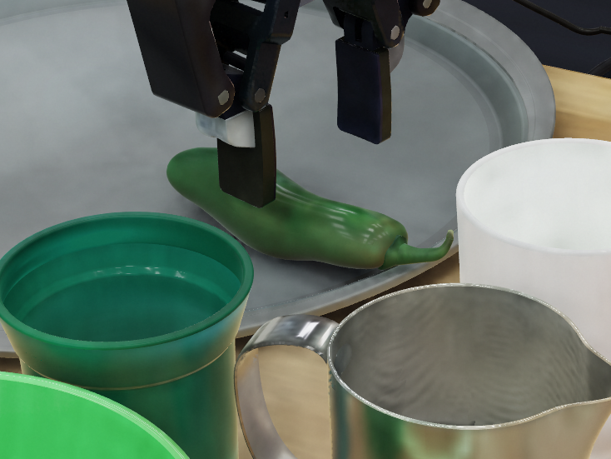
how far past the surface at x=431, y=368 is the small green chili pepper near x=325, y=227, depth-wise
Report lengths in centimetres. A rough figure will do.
about 13 cm
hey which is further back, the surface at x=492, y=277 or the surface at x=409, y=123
the surface at x=409, y=123
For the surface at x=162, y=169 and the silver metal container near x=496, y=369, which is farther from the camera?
the surface at x=162, y=169
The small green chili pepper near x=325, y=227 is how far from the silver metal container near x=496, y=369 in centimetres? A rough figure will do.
about 15 cm
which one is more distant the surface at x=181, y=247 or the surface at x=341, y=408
the surface at x=181, y=247
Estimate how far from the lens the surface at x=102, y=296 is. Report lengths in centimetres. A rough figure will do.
about 60 cm
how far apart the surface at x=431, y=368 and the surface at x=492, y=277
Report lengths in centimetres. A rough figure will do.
about 4 cm
